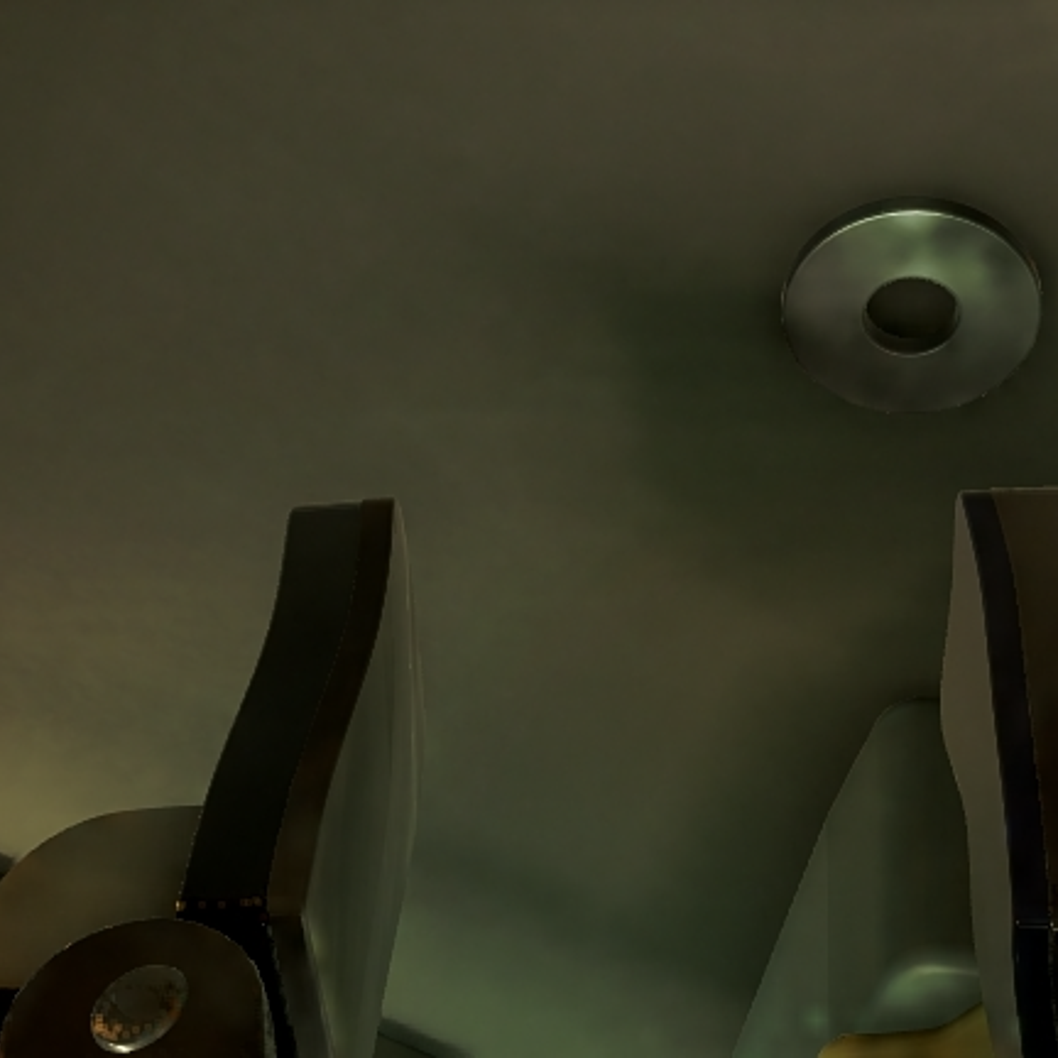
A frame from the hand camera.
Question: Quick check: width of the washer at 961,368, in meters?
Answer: 0.019 m

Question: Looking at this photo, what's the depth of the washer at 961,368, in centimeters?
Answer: 16.2 cm

